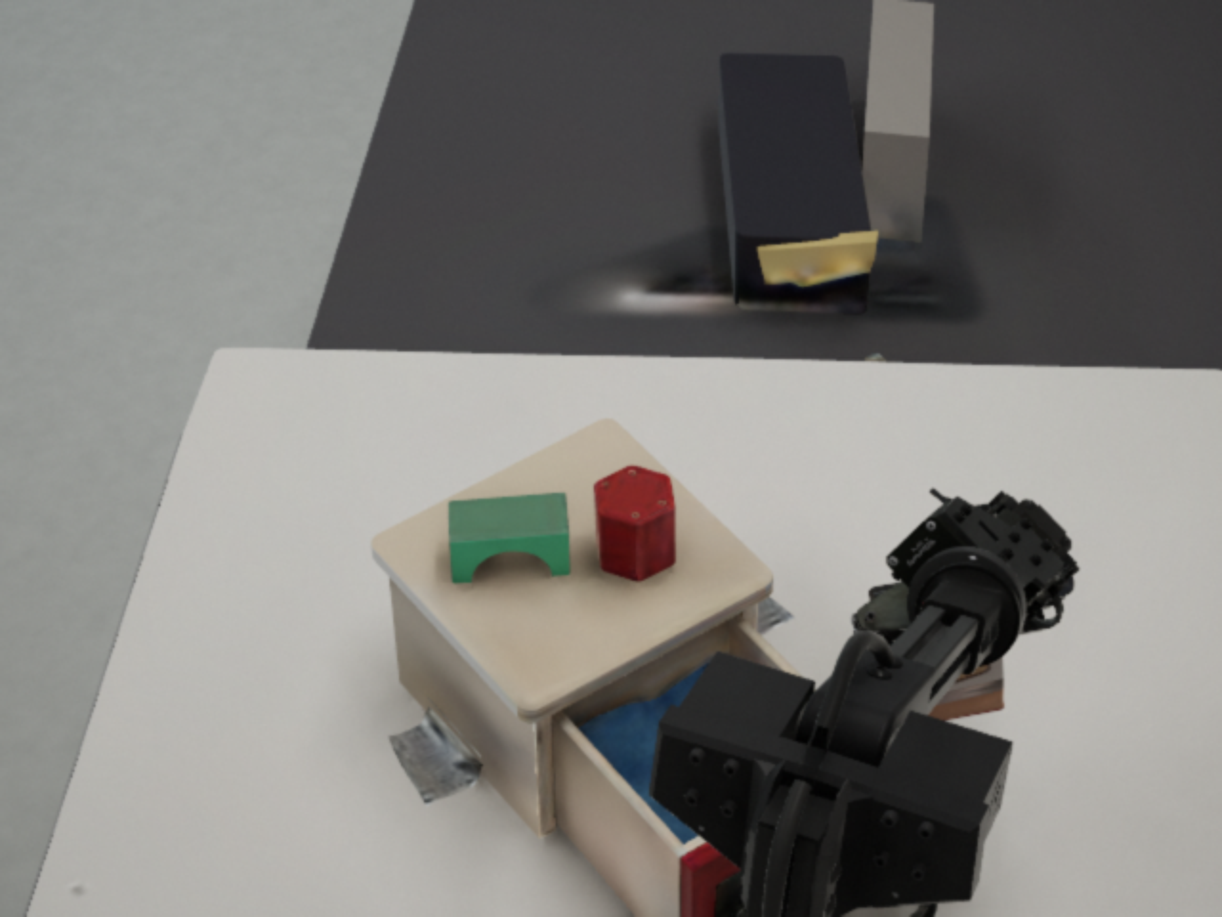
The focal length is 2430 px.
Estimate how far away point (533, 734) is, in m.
1.17
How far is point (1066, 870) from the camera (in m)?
1.20
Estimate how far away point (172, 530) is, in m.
1.39
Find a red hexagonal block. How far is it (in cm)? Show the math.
Location: (629, 547)
Opposite edges: (634, 466), (634, 580)
Size in pixels = 580 − 466 = 114 px
Physical size ≈ 5.7 cm
Distance from the camera = focal length × physical size / size in pixels = 2430 × 5.7 / 114 = 121.5 cm
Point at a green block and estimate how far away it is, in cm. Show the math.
Location: (495, 514)
Opposite edges: (448, 542), (568, 533)
Size in pixels = √((568 − 448)² + (542 − 533)²) = 120 px
Physical size ≈ 5.9 cm
Distance from the camera = focal length × physical size / size in pixels = 2430 × 5.9 / 120 = 119.5 cm
